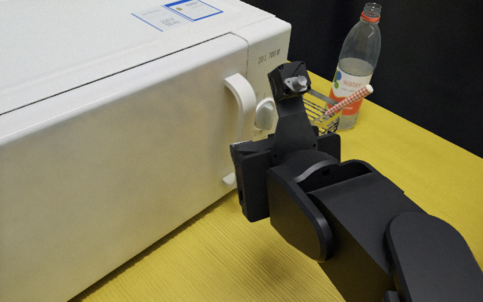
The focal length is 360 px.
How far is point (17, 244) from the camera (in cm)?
32.3
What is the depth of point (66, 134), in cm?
30.0
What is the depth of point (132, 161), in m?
0.37
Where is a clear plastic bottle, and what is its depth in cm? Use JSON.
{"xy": [354, 47], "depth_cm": 59.7}
